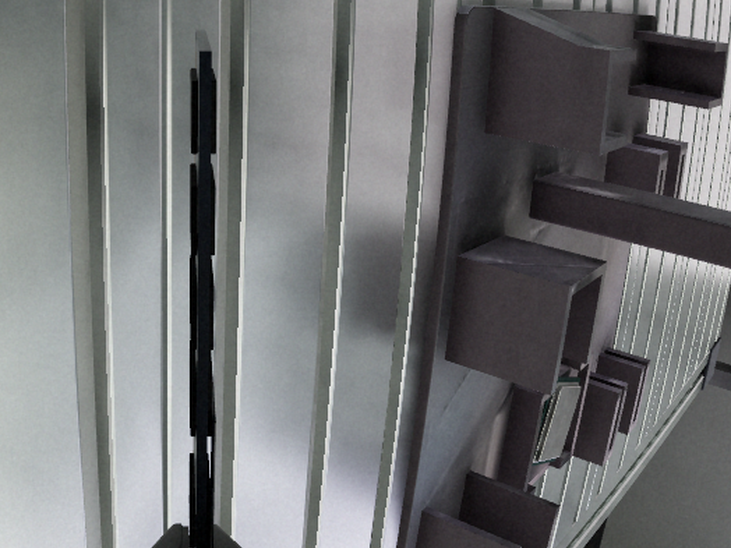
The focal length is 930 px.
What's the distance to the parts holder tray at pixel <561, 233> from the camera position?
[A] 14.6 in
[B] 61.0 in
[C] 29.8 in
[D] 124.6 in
[A]
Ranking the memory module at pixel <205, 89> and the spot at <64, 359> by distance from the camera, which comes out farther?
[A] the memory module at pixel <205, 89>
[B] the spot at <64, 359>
[B]
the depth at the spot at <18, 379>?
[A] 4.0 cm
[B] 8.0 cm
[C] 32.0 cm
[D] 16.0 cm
[D]
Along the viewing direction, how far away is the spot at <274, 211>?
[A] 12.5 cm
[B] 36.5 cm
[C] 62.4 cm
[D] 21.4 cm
[D]
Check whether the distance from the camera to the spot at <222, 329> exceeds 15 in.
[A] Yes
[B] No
[B]
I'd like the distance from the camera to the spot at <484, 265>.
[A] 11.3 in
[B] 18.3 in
[A]
